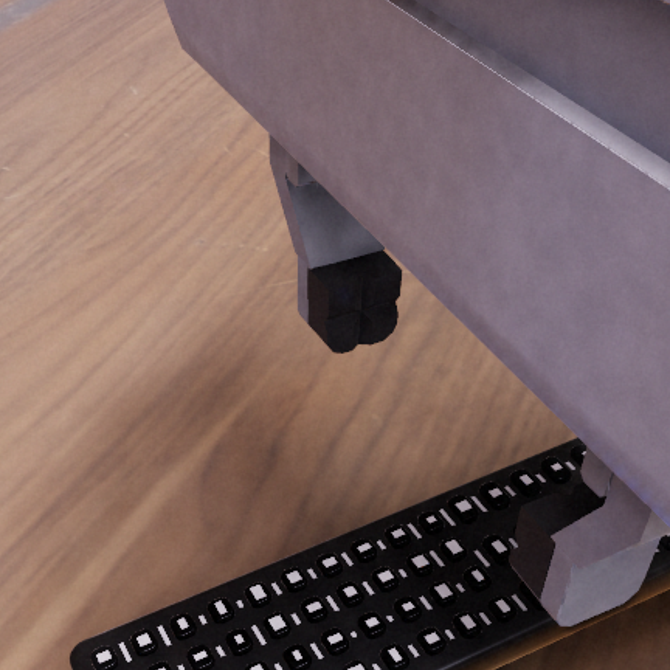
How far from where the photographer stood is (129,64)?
1.629 ft

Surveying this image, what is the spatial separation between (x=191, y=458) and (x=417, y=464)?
0.064 meters

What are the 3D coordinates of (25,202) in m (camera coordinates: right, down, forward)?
(-0.118, -0.049, 0.395)

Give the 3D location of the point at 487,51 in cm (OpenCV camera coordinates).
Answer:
(1.9, -3.4, 13.5)

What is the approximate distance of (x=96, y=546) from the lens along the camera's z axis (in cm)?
25.6

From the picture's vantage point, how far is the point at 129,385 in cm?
30.9

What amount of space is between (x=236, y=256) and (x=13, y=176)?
0.107 meters

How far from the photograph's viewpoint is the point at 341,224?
22.2 cm

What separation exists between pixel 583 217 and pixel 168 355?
0.217 m

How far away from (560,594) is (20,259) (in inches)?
10.20

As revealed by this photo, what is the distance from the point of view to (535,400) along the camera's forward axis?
0.309m

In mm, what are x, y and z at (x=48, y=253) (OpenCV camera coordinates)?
(-102, -28, 367)

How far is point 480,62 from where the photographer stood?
133mm

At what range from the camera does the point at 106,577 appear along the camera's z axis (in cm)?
24.8

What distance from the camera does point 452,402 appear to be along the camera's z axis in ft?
1.008

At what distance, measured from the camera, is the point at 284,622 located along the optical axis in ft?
0.707
